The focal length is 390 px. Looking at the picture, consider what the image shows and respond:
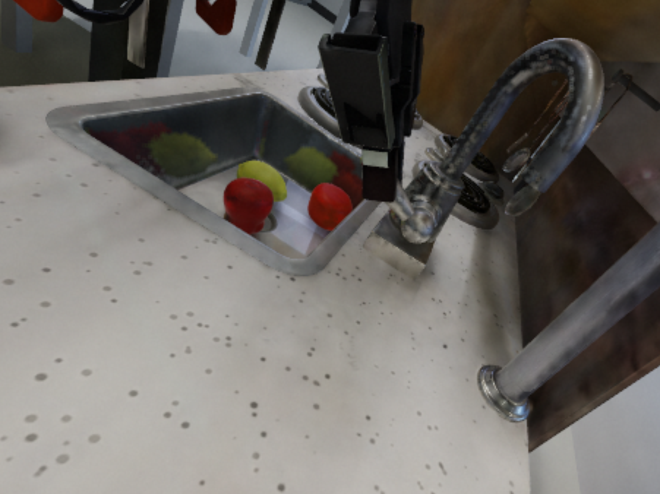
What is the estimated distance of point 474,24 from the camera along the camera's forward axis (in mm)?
658

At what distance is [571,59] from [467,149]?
92 mm

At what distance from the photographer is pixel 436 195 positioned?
300mm

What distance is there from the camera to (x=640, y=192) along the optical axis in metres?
0.220

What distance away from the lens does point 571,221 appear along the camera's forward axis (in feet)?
1.174

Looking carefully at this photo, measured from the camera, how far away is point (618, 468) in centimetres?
101.4

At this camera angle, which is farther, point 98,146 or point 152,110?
point 152,110

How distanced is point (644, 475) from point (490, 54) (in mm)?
1378

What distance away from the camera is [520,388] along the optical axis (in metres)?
0.224

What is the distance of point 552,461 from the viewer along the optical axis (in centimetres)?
94.4

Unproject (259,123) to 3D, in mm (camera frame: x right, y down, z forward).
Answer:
(-67, -134, 477)

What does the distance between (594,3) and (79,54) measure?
1669 mm

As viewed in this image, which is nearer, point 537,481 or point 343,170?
point 343,170

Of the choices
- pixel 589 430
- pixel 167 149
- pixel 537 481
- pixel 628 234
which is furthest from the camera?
pixel 589 430

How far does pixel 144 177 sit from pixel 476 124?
22.0cm

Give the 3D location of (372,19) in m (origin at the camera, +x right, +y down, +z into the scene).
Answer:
(0.024, -0.111, 0.203)

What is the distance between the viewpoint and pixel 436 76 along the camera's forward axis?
0.715 metres
